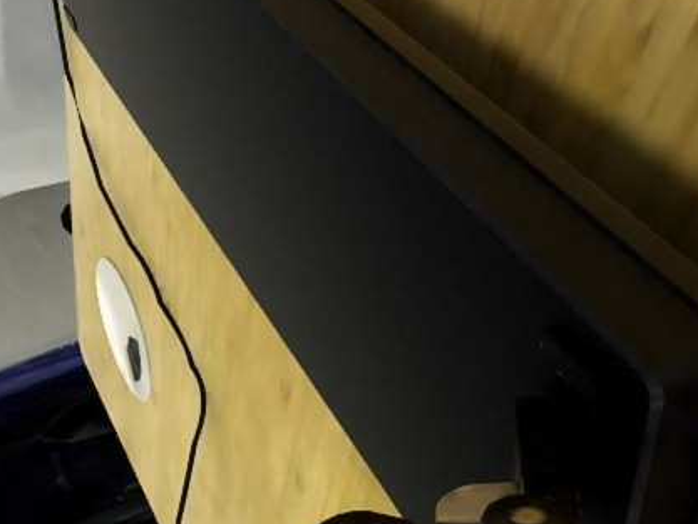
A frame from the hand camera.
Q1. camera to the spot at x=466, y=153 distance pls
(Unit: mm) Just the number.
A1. 183

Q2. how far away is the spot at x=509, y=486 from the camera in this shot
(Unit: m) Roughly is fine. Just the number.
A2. 0.14

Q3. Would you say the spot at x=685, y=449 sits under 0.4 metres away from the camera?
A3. Yes.

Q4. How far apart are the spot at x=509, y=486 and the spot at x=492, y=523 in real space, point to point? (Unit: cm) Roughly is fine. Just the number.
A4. 2

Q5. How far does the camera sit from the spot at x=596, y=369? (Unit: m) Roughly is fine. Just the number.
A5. 0.15

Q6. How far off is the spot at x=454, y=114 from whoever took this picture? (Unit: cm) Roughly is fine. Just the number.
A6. 19

